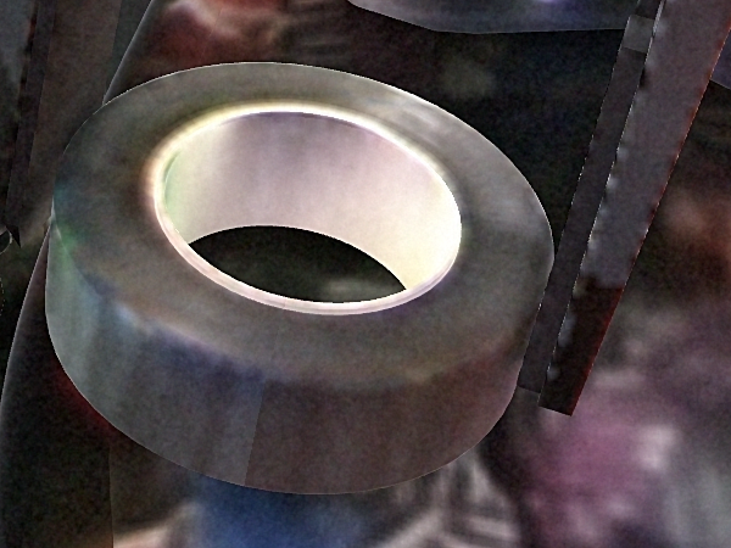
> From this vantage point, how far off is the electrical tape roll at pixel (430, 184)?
215 mm
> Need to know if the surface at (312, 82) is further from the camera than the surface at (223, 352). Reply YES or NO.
YES
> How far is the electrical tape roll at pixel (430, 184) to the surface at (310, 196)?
20 mm
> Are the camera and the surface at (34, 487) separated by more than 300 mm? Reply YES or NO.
NO
